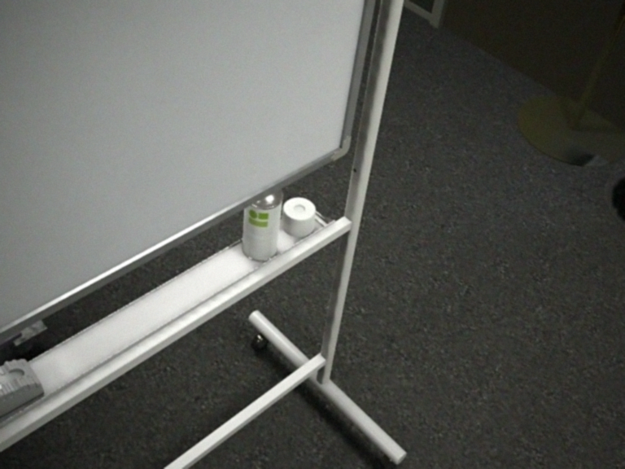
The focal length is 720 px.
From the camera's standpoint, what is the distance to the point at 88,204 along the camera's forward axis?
2.879 ft

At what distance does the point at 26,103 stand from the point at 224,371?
130.8cm

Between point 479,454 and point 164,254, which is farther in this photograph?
point 164,254

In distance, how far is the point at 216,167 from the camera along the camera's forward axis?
1.008 m

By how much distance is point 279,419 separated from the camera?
185.1 centimetres

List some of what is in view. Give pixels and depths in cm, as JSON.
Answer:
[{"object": "white roll", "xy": [299, 225], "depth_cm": 133.1}]

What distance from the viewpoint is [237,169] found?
104.5 centimetres

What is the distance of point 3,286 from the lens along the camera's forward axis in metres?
0.863

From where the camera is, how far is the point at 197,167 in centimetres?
97.8

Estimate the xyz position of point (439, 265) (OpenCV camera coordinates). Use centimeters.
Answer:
(40.0, 9.8, 226.1)

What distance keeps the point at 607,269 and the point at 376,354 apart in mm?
853

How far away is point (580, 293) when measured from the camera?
2234mm

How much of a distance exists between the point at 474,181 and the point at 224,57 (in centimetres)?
179.7

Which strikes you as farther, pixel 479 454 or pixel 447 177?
pixel 447 177

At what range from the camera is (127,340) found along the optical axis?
1.164 meters

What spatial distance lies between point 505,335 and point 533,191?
2.175 ft

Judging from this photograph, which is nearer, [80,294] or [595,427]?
[80,294]

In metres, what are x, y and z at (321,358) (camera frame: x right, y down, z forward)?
(0.022, 0.296, 1.718)
